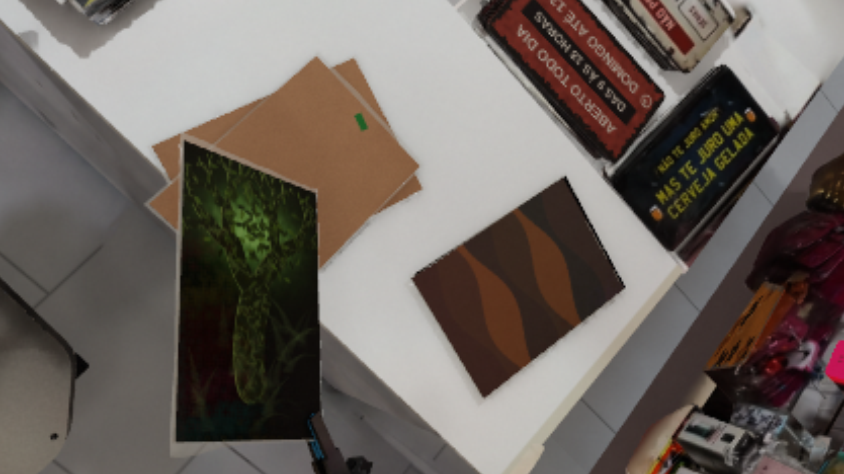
**Question:** Across, is the flat rectangular panel at <513, 268> bigger than 0.14 m?
a: No b: Yes
**Answer:** b

**Question:** For this image, determine the depth of the flat rectangular panel at <513, 268>.
a: 4.971 m b: 2.383 m c: 0.548 m d: 1.142 m
**Answer:** d

**Question:** What distance is the dark green plaque at <258, 242> from the camera at?
a: 1.421 m b: 2.429 m c: 0.831 m d: 0.486 m
**Answer:** c

